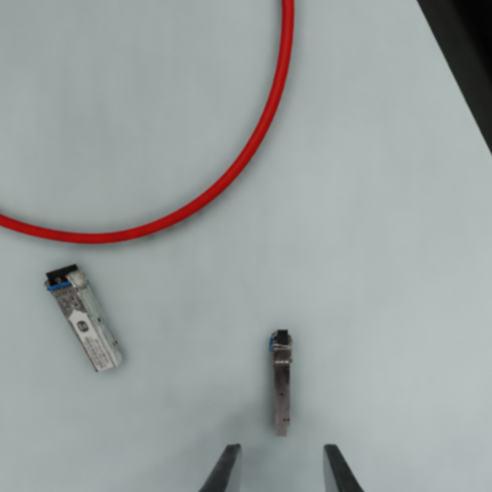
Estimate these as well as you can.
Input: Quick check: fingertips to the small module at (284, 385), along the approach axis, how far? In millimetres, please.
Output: Roughly 26 mm ahead of the tips.
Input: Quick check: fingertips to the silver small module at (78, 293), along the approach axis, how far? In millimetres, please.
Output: Roughly 15 mm ahead of the tips.
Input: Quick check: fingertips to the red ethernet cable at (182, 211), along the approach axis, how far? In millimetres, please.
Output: Roughly 7 mm ahead of the tips.
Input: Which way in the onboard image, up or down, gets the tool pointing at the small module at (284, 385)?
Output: Move the hand up.
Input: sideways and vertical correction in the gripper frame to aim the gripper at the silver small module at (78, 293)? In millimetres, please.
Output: The alignment correction needed for the silver small module at (78, 293) in the tool frame is 105 mm to the left and 79 mm up.
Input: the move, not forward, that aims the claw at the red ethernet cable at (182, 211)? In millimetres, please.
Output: Roughly 50 mm to the left and 119 mm up.
